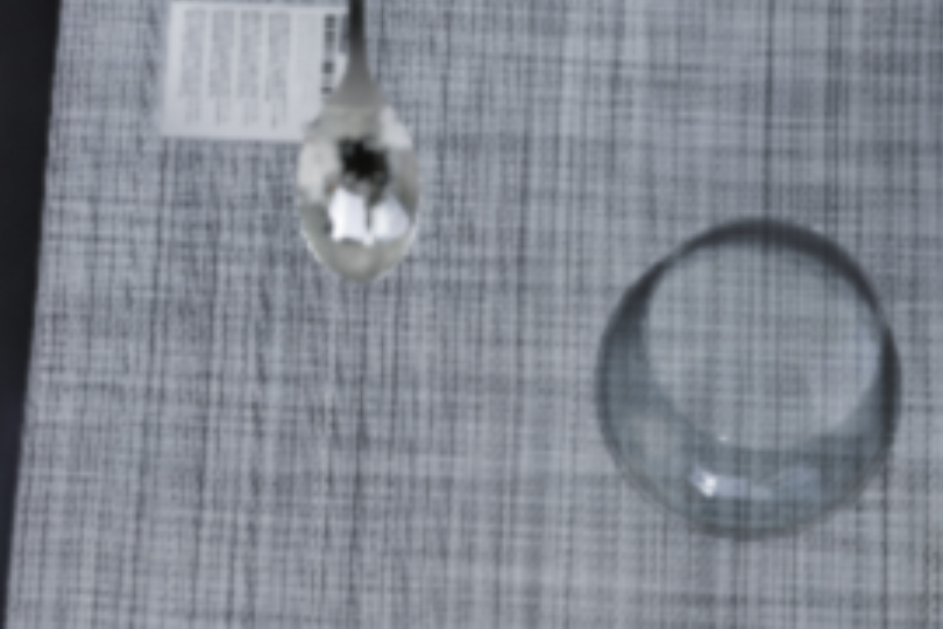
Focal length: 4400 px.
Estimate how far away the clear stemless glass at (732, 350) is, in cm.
130.6
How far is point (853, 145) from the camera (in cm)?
138.2
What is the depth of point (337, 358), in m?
1.366
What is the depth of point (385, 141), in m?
1.205
